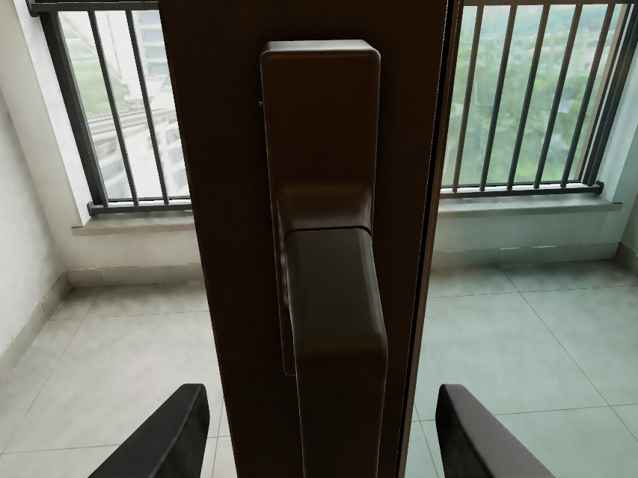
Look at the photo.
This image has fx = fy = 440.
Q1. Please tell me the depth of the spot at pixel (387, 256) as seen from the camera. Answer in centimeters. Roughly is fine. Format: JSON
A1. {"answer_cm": 16}

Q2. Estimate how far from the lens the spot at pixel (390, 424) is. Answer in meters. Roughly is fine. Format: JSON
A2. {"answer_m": 0.20}

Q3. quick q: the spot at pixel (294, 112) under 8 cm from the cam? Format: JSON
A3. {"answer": false}

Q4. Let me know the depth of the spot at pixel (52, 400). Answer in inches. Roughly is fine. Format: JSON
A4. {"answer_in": 56}

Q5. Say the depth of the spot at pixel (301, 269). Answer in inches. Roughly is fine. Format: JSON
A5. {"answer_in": 4}

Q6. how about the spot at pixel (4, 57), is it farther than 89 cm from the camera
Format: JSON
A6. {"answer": true}

